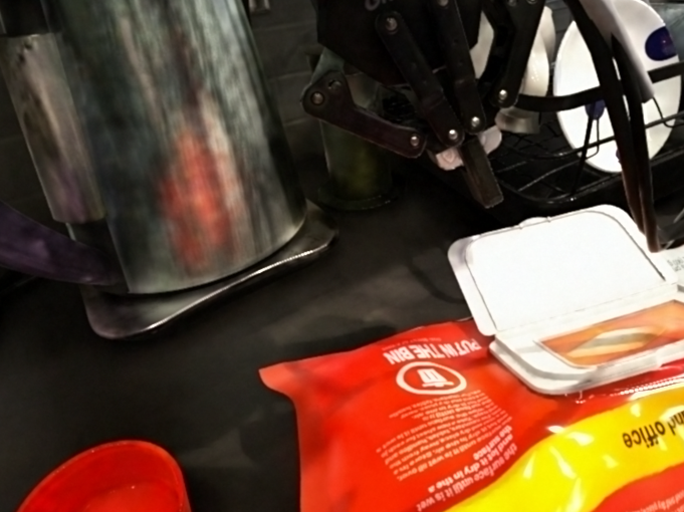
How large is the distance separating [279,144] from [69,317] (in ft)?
0.58

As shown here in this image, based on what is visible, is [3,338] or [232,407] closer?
[232,407]

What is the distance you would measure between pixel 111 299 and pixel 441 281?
209 millimetres

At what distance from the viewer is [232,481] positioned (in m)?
0.26

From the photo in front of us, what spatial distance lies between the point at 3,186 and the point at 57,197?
0.509 ft

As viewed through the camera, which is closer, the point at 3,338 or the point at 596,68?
the point at 596,68

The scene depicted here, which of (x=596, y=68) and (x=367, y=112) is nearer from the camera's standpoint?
(x=596, y=68)

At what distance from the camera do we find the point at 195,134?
303 mm

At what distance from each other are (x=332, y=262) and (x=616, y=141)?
10.85 inches

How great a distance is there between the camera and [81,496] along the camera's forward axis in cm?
23.7

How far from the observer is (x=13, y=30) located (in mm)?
279

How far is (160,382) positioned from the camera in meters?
0.32

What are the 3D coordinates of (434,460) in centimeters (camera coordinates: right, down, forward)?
(3.3, 6.6, 17.4)

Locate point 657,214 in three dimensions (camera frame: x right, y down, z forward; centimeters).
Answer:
(24.9, -3.2, 35.0)

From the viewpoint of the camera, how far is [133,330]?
33.5 centimetres

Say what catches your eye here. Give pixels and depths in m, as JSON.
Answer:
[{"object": "red packet", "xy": [642, 445], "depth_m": 0.160}]

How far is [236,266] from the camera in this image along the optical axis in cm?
34.8

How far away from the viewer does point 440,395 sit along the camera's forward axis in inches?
7.83
